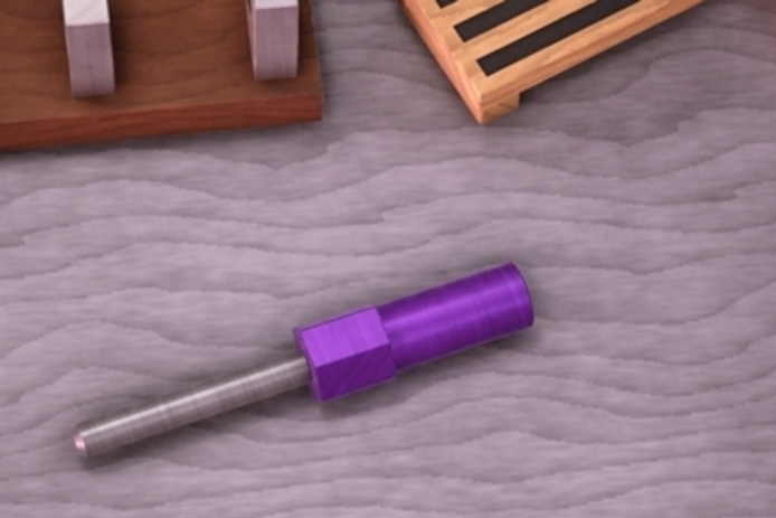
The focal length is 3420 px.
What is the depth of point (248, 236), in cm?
60.7
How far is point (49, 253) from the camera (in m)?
0.60
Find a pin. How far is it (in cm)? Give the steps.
Location: (346, 344)
Edge pixels: (73, 443), (528, 291)
Size in pixels = √((528 − 73)² + (443 − 291)²) = 480 px
True size ≈ 8.2 cm
Distance from the camera = focal length × true size / size in pixels = 3420 × 8.2 / 480 = 58.4 cm
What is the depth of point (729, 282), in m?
0.61
